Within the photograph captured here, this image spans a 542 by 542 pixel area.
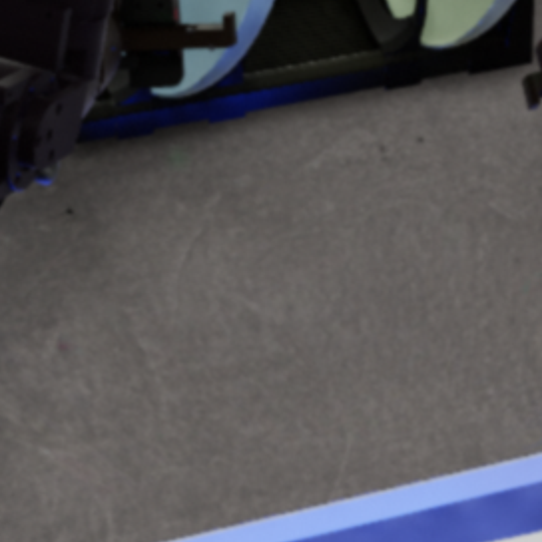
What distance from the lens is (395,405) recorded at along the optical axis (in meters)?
2.210

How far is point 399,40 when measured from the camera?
2370 millimetres

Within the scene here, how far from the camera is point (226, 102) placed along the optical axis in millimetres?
2355

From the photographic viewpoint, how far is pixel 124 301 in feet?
7.434

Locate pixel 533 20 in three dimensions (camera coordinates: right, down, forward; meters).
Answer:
(0.157, -0.150, 2.374)

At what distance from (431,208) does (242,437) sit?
20.8 cm

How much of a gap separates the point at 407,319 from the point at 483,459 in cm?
11.2

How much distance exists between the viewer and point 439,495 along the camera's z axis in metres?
2.184

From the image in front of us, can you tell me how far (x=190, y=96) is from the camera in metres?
2.350

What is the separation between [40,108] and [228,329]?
1.190 feet

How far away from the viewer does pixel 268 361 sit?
2.233 meters

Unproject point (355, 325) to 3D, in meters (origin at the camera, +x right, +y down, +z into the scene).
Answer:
(0.048, 0.031, 2.252)

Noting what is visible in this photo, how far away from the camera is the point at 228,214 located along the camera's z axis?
2314 mm

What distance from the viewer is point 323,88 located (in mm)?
2370

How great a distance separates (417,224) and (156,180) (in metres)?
0.156

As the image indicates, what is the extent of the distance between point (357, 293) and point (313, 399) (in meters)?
0.085

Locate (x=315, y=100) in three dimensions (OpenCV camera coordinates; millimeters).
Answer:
(27, -102, 2380)
